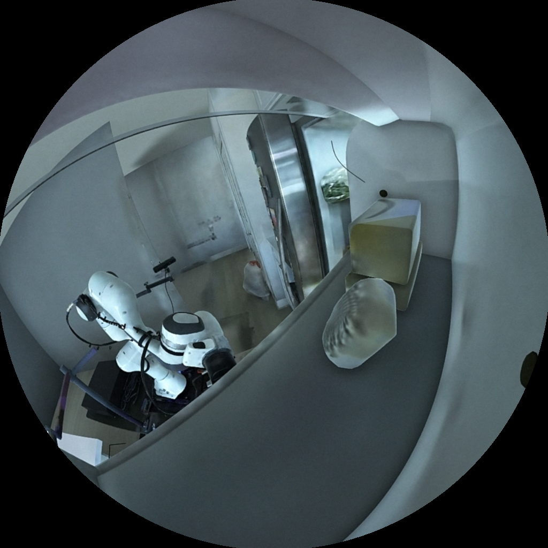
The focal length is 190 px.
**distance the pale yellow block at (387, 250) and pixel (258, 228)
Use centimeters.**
182.1 cm

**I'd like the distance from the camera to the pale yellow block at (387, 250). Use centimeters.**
10.4 cm

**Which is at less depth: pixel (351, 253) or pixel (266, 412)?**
pixel (266, 412)

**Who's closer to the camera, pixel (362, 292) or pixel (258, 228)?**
pixel (362, 292)

